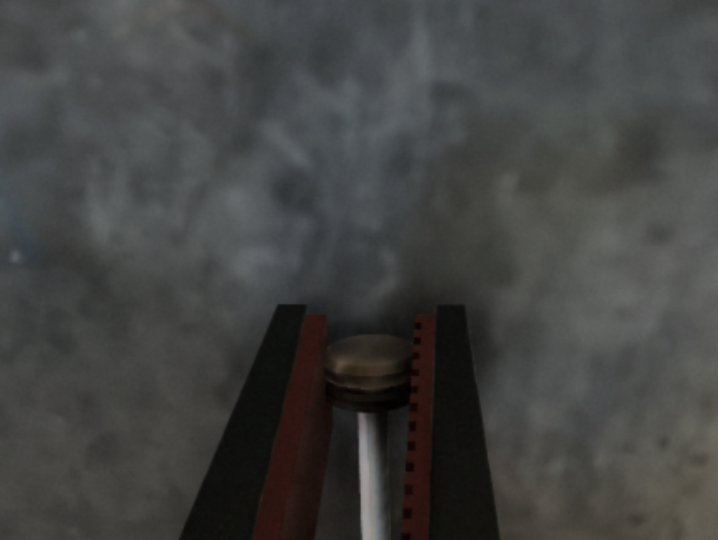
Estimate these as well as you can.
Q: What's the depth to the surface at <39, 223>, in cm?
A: 17.6 cm
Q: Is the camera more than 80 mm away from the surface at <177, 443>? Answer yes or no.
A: yes
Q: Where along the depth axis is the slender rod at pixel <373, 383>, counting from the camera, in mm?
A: 157 mm
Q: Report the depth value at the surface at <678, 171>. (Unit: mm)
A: 166 mm
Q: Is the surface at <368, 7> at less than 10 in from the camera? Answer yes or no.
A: yes
